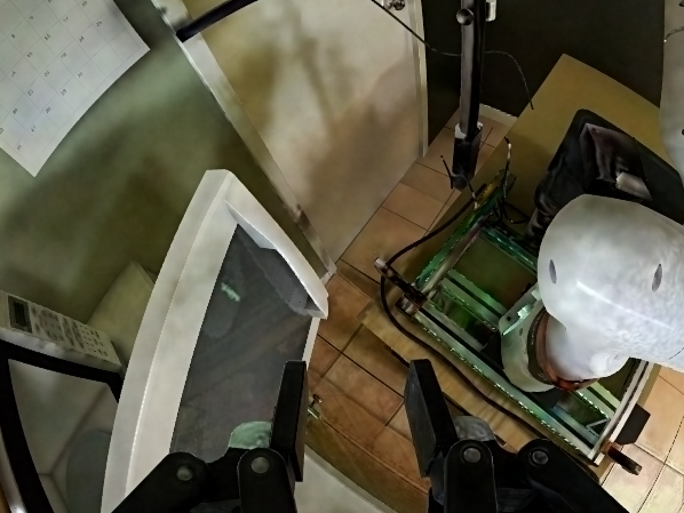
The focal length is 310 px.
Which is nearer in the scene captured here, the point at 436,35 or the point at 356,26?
the point at 356,26

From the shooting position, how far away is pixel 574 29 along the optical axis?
0.898m

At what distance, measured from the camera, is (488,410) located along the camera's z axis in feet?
1.582

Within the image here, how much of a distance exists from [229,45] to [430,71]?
3.570 ft

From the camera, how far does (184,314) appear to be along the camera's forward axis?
0.596ft

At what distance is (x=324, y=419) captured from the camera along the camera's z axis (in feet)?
2.077

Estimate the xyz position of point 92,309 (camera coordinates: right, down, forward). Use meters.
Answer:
(-0.591, 0.128, 0.574)

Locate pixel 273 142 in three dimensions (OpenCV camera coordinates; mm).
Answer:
(-190, -322, 830)

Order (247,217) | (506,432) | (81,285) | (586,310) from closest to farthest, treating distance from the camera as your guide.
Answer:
(586,310) → (247,217) → (506,432) → (81,285)

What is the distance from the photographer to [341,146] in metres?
1.096

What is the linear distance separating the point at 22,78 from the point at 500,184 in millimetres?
930

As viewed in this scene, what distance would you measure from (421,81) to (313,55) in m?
0.698

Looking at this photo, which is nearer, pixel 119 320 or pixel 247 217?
pixel 247 217

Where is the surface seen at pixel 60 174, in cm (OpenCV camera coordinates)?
(-51.1, -14.8, 39.4)

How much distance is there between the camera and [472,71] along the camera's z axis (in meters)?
0.424

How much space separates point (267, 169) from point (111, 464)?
79.3cm

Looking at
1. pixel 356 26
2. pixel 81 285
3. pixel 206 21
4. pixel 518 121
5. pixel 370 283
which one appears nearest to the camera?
pixel 206 21

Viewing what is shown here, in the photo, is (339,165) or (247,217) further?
(339,165)

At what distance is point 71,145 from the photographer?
1.277 ft

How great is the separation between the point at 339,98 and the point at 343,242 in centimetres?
72.6

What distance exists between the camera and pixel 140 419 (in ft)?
0.471

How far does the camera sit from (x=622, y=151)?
36.4 centimetres

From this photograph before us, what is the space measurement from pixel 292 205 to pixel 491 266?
0.647 meters
